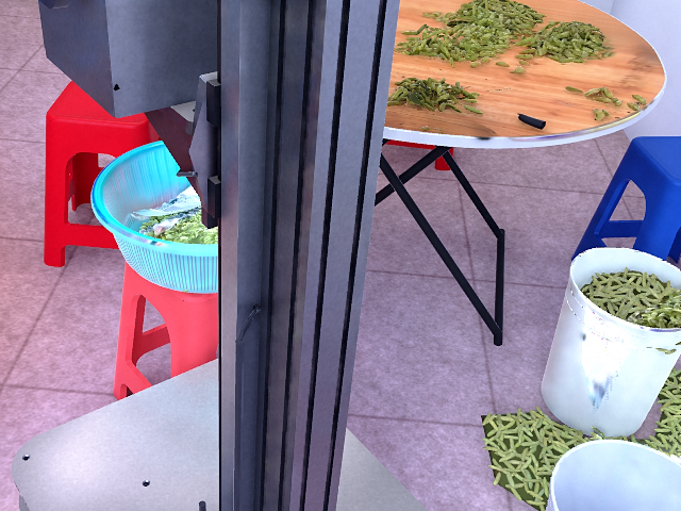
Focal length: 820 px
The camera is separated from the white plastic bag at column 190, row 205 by 173 centimetres.
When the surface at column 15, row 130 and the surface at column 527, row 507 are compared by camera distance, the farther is the surface at column 15, row 130.
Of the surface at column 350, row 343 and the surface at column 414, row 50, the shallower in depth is the surface at column 350, row 343.
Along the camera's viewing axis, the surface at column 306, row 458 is 99 centimetres out.
